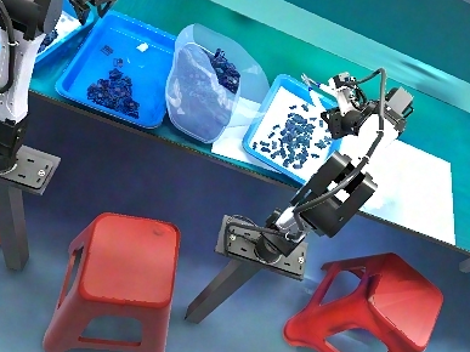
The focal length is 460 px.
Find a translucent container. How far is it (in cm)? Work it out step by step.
Position in the image: (190, 89)
Edge pixels: (171, 67), (265, 114)
Size in pixels = √((265 − 171)² + (114 − 67)²) = 105 px
Actual size ≈ 27.9 cm
Depth = focal length × actual size ÷ size in pixels = 460 × 27.9 ÷ 105 = 122.2 cm
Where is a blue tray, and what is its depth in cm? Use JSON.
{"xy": [149, 91], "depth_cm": 123.9}
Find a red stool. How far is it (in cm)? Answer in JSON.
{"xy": [403, 314], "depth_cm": 147.8}
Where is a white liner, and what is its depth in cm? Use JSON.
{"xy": [282, 97], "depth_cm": 139.6}
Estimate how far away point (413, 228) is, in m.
1.318
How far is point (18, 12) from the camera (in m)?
0.776
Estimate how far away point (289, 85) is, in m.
1.408
